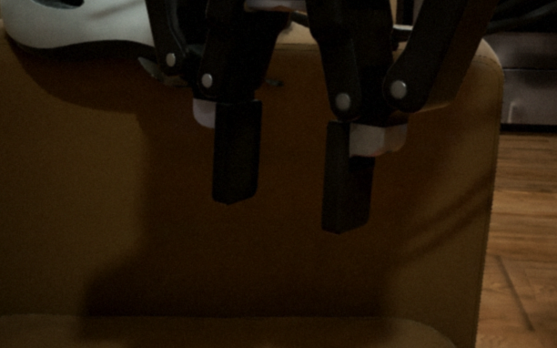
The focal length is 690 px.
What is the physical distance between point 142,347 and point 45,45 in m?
0.26

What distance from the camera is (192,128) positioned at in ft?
1.92

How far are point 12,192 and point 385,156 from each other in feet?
1.13

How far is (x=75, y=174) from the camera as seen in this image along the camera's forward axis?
2.037 ft

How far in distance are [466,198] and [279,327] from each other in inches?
7.67

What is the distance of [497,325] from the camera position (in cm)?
137.7

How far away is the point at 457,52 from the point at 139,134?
1.413 ft

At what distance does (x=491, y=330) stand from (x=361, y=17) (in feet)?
4.15

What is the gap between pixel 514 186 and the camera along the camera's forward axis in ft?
6.55

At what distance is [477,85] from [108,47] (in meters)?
0.28

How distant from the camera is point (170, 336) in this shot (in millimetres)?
605

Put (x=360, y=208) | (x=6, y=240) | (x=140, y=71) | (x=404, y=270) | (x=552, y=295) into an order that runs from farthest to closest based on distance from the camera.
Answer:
(x=552, y=295)
(x=6, y=240)
(x=404, y=270)
(x=140, y=71)
(x=360, y=208)

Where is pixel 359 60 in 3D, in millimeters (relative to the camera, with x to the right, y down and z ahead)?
(25, -35, 211)

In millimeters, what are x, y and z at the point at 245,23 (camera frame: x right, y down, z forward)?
(-11, -52, 237)

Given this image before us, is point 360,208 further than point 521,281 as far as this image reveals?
No

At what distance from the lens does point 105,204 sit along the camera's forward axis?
0.63 m

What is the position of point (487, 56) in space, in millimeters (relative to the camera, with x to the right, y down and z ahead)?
(161, -91, 534)

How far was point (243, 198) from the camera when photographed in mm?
263

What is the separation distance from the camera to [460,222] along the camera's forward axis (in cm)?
58.0

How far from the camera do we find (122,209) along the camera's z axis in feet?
2.06

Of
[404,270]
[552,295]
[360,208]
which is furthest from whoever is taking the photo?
[552,295]

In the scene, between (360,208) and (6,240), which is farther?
(6,240)
